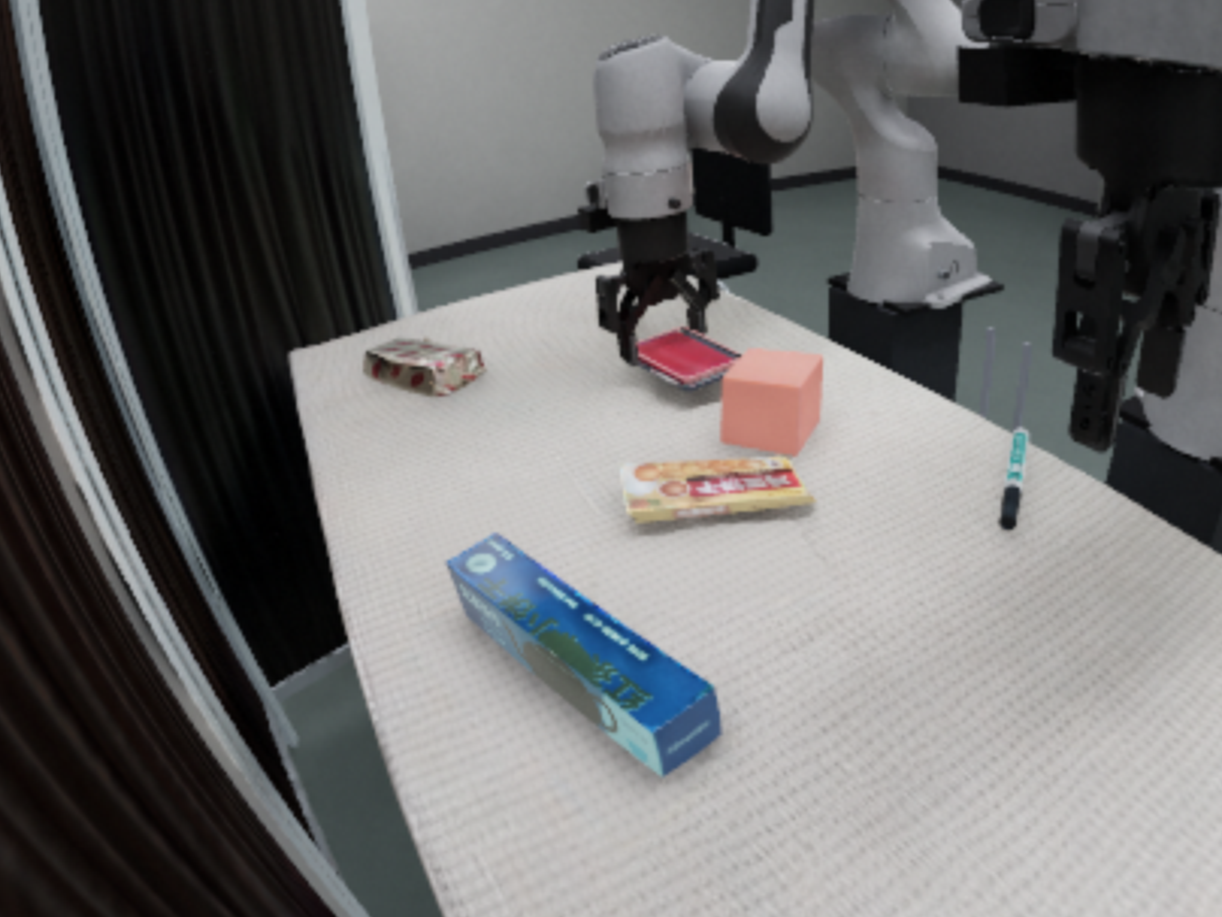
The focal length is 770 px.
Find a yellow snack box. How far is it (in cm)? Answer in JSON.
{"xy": [660, 491], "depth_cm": 61.7}
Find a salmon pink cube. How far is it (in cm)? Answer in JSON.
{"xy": [757, 400], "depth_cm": 67.6}
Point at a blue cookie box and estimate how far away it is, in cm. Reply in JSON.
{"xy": [666, 724], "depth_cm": 37.7}
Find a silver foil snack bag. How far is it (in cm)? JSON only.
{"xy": [446, 370], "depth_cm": 86.7}
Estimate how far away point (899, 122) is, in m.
0.911
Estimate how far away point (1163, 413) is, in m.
0.635
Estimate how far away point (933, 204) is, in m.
0.950
